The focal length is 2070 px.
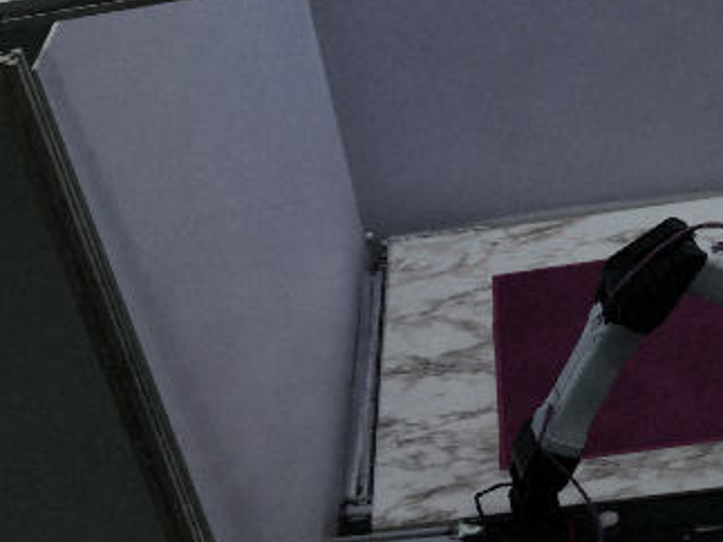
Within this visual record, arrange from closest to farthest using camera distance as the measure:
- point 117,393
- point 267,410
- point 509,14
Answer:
point 117,393 < point 267,410 < point 509,14

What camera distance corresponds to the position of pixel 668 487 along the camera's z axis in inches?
106.30

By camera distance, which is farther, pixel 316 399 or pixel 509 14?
pixel 509 14

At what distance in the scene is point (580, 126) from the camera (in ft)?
10.611

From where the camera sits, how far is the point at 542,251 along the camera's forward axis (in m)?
3.225

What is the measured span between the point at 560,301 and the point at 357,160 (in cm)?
43.2

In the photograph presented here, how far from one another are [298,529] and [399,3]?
0.916m

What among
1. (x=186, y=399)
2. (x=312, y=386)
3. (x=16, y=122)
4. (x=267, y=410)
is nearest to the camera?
(x=16, y=122)

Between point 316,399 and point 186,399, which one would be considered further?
point 316,399

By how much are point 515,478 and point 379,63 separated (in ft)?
2.738

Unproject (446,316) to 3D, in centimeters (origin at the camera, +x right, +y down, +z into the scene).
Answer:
(12.8, 6.9, 312.8)

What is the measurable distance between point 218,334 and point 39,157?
514 mm

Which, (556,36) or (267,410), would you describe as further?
(556,36)

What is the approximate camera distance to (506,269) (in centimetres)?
320.3

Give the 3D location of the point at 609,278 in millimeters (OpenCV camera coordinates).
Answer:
(299, 9, 2495)

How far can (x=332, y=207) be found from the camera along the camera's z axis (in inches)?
124.11

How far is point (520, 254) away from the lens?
10.604 feet

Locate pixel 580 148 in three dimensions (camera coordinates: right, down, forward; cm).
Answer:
(34.5, -19.2, 325.5)

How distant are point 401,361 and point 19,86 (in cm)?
126.3

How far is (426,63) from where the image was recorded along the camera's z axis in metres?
3.200

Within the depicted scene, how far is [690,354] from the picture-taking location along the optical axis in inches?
115.15

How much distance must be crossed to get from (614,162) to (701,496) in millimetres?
747

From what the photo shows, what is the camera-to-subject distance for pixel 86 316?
6.634 feet
